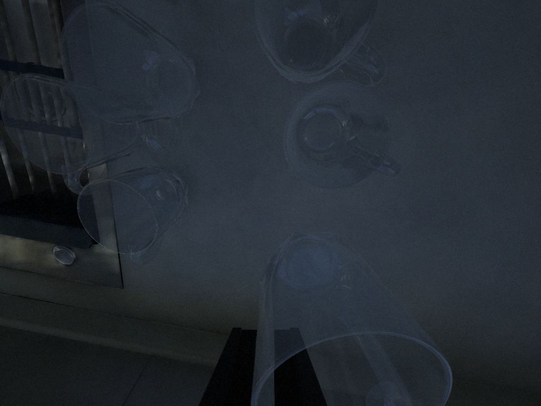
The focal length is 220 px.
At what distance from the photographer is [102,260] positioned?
0.33 m

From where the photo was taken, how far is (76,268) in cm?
34.2

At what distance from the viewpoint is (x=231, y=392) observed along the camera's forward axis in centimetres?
7.4

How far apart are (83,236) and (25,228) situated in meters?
0.09

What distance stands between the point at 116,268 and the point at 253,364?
33.5cm

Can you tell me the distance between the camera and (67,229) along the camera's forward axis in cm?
31.3

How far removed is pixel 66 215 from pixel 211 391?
1.360 feet

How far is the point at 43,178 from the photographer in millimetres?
490

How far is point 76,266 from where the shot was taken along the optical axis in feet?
1.12

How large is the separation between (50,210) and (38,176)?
0.706 ft

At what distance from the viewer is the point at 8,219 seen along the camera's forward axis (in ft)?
1.04

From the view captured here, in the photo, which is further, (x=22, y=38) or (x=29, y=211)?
(x=22, y=38)

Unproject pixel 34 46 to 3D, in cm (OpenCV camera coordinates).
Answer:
(-32.2, -21.3, 30.7)

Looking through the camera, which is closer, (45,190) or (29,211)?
(29,211)

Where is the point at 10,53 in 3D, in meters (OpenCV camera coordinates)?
(-0.361, -0.207, 0.312)

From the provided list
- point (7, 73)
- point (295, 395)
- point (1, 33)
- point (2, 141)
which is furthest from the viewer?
point (1, 33)

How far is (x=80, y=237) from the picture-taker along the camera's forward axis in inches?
12.46
